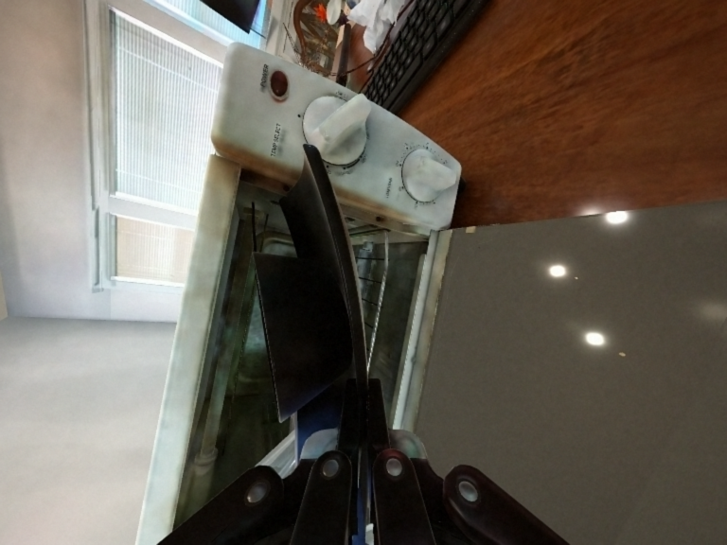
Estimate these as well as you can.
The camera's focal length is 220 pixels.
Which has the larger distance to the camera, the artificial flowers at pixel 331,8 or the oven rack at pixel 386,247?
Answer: The artificial flowers.
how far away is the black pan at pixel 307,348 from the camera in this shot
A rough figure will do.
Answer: 4 inches.
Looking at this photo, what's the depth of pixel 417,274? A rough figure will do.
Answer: 8 inches.
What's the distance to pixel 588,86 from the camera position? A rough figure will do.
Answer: 6 inches.
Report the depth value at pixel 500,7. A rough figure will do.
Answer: 8 inches.
